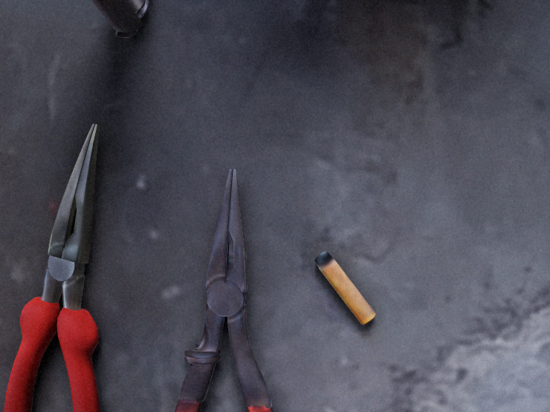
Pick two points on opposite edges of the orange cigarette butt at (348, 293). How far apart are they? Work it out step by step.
Actual span ≈ 3.7 cm
Opposite edges: (319, 254), (370, 321)
Span in pixels = √((370 − 319)² + (321 − 254)²) = 84 px
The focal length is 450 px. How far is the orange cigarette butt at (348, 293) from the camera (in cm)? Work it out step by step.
Depth = focal length × actual span ÷ span in pixels = 450 × 3.7 ÷ 84 = 19.8 cm
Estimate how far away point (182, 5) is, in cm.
21.7
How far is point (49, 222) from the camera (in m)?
0.197
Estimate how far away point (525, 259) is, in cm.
19.9
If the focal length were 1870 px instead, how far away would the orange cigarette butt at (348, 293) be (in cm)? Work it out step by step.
Depth = focal length × actual span ÷ span in pixels = 1870 × 3.7 ÷ 84 = 82.4 cm
